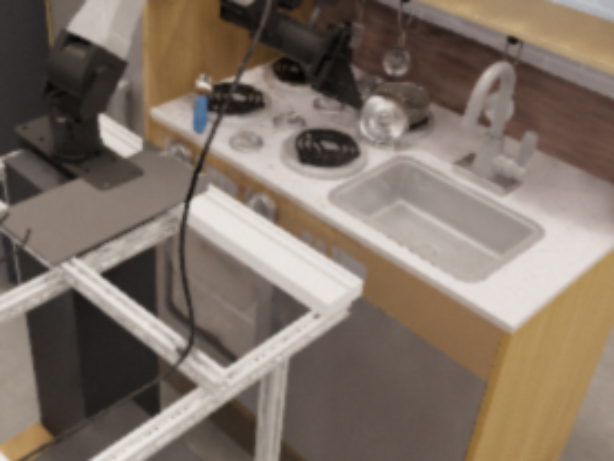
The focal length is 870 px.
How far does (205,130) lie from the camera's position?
1374 millimetres

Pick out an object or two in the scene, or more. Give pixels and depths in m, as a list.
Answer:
- silver metal lid (388, 112): 1.371 m
- tap spout (492, 76): 1.171 m

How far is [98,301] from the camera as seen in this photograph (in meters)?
0.908

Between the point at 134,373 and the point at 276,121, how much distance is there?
45.5cm

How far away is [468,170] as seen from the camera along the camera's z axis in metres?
1.312

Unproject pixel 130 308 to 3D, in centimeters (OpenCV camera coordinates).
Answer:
(-18.4, 8.1, 89.3)

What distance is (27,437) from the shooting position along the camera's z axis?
1.405m

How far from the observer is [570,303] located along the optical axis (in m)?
1.198

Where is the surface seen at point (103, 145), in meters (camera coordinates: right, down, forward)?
(-0.263, -0.109, 1.110)

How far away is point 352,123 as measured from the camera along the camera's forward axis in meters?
1.426

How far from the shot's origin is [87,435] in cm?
104.5

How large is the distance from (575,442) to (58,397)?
3.294 ft

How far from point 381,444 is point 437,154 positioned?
450 millimetres

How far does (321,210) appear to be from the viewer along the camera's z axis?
1223 mm

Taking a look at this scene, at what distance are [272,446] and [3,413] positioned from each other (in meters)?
0.885
